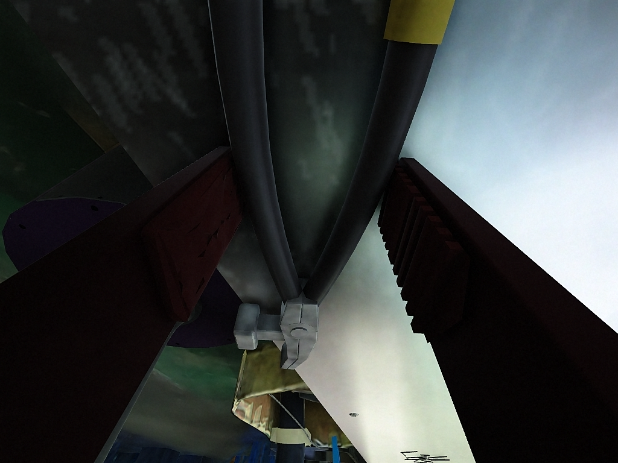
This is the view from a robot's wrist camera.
can u tell if point (436,363) is left or right of gripper Answer: right
how far ahead along the gripper direction is point (359,406)
Give it in mm. Digits only. Answer: 36
Side offset from my fingertips to point (359,406) (mm)? Digits only. Count right as positive. Answer: 42
Check the distance from my fingertips to point (366,287). Give it in mm. Digits only. Answer: 58
With 40 mm more along my pointing direction, would I still be short of point (436,363)? Answer: no
